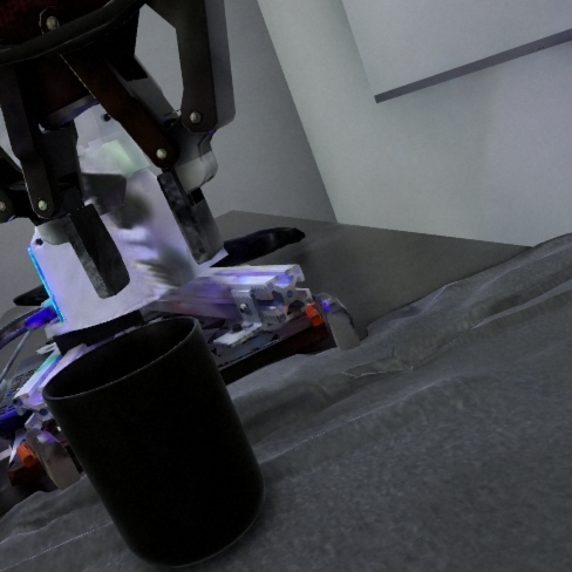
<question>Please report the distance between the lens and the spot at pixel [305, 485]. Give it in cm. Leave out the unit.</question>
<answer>35.1</answer>
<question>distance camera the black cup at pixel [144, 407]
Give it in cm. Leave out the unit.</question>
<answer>28.8</answer>
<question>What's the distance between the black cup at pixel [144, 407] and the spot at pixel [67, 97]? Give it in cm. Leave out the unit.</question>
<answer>13.2</answer>
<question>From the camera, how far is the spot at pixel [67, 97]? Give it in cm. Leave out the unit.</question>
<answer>25.3</answer>
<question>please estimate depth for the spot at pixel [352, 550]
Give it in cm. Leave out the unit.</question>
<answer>28.8</answer>
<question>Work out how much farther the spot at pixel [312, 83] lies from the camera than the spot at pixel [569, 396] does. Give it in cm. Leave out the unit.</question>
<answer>167.9</answer>
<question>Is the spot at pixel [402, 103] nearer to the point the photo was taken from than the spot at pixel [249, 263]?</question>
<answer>no</answer>
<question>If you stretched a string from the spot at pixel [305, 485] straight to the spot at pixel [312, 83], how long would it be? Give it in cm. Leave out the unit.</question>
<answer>181.3</answer>
